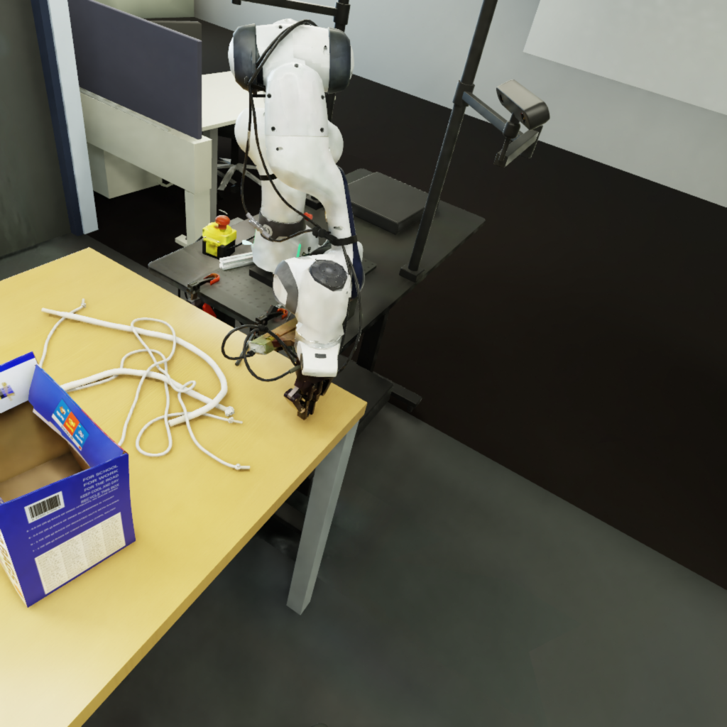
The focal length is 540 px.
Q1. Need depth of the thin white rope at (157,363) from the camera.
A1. 3.8 ft

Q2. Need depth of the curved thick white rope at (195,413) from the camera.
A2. 3.6 ft

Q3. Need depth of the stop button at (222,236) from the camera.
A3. 5.0 ft

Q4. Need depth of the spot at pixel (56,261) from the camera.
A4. 4.7 ft

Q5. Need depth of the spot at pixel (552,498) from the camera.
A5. 8.0 ft

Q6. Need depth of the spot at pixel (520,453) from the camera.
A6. 8.6 ft

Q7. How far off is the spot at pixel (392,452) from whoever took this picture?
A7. 8.1 ft

